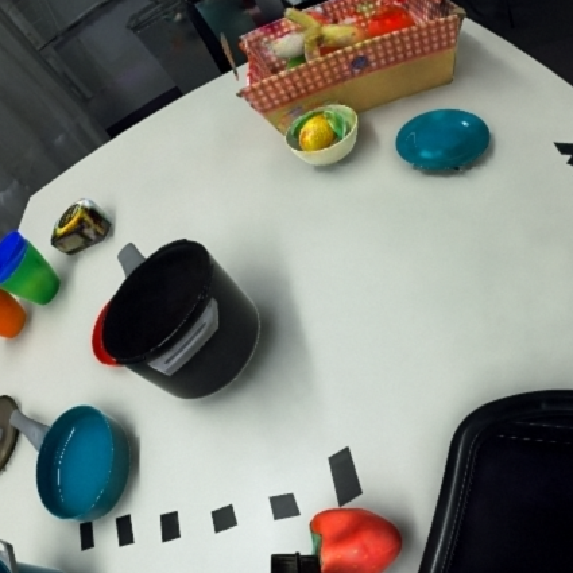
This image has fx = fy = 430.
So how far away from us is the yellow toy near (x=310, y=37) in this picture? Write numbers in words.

four hundred twenty-five millimetres

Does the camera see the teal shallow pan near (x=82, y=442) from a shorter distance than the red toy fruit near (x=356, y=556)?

no

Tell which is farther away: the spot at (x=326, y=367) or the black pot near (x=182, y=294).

the black pot near (x=182, y=294)

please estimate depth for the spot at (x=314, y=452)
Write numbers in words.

two hundred eighty-eight millimetres

